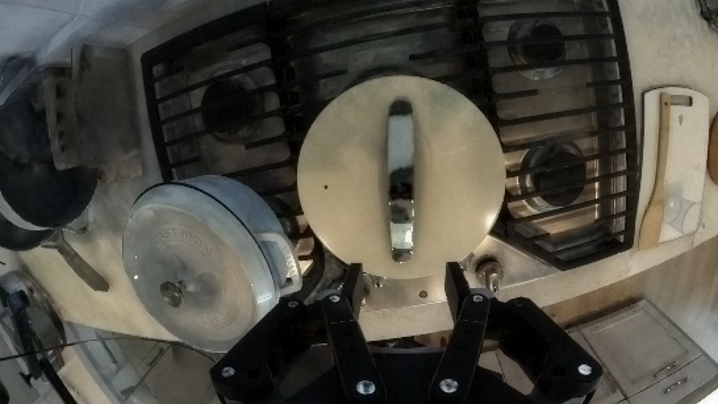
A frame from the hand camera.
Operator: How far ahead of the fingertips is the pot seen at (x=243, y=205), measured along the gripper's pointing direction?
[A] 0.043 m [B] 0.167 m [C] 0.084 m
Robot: B
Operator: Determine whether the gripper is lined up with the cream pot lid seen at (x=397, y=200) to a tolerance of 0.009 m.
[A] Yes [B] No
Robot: B
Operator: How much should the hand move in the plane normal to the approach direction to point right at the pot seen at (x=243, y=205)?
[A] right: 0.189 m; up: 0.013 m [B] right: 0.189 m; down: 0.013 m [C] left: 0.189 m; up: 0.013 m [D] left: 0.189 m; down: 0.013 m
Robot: D
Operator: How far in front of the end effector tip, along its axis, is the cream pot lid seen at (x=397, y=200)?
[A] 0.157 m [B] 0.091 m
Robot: B
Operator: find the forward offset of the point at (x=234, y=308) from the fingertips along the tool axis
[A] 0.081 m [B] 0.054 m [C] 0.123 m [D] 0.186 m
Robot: C
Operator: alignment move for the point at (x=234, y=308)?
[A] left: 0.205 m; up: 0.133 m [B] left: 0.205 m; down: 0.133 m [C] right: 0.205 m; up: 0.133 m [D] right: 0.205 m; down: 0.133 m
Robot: B
